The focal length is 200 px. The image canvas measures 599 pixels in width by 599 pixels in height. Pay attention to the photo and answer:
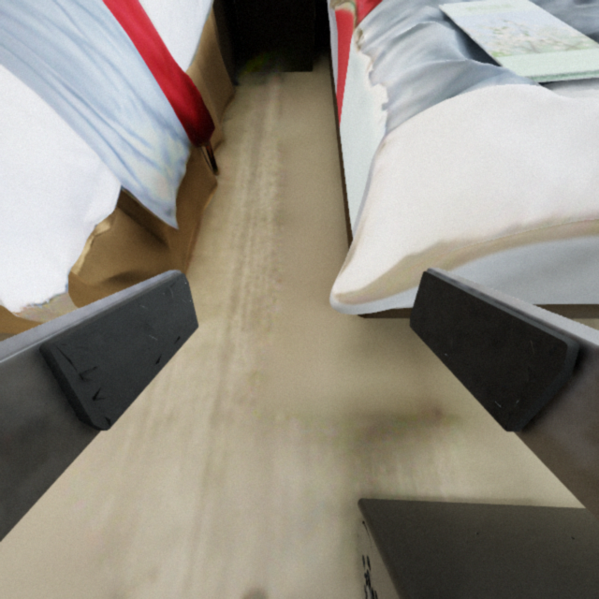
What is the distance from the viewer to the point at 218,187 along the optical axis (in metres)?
0.88

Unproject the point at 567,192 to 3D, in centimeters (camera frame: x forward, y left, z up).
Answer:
(15.8, -21.6, 8.6)

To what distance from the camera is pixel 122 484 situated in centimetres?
49.8

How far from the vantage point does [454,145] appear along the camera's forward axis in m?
0.18

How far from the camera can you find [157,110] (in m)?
0.48

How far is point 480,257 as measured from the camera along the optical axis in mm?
185

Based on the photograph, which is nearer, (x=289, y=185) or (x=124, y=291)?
(x=124, y=291)

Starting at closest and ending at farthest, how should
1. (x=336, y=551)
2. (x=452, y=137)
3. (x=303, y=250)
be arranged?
(x=452, y=137) < (x=336, y=551) < (x=303, y=250)

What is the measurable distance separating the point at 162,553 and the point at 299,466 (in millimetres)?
354

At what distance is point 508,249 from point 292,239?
660 mm

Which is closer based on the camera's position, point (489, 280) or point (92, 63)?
point (489, 280)

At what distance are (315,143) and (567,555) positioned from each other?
1.41 meters

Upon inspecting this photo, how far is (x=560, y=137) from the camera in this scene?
0.16m

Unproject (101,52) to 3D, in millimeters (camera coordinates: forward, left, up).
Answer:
(357, 360, 449)

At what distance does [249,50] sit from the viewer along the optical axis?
1.16 m

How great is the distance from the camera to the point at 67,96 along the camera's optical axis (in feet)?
1.01

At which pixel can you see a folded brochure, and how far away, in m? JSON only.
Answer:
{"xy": [562, 77], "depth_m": 0.204}

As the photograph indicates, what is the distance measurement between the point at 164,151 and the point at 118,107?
0.397 ft
